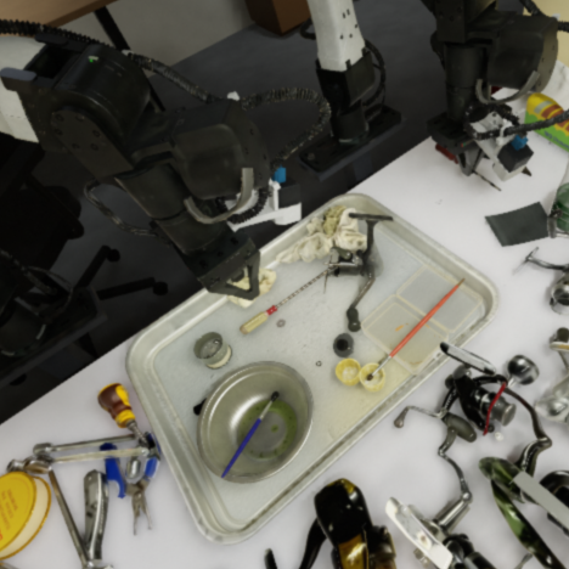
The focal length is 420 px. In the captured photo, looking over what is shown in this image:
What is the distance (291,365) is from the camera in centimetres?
55.1

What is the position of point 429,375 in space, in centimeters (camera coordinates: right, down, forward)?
(16.5, 10.2, 45.2)

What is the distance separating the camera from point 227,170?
1.158 feet

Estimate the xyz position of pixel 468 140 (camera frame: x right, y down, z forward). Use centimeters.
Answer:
(25.2, -19.5, 54.1)

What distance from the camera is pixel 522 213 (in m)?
0.57

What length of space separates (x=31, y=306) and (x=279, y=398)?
1807mm

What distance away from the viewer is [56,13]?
1909 millimetres

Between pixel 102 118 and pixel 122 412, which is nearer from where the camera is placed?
pixel 102 118

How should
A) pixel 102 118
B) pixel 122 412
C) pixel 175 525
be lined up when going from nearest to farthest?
pixel 102 118 < pixel 175 525 < pixel 122 412

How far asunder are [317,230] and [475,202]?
0.25 metres

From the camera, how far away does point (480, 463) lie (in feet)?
1.26

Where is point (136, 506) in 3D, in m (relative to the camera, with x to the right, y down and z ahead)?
(-0.159, 0.249, 0.504)

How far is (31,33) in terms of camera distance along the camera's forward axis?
342 millimetres

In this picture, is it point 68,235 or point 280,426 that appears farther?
point 68,235

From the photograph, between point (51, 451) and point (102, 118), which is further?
point (51, 451)

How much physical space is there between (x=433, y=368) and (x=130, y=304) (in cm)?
156.3

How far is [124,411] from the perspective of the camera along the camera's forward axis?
0.56 metres

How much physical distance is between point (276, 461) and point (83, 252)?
190.7cm

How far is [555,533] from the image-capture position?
35.6 centimetres

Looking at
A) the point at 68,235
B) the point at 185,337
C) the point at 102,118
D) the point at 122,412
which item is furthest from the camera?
the point at 68,235

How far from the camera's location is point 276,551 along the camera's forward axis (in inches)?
16.99

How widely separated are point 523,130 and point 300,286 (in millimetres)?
352

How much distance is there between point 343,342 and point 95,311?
1.295 ft
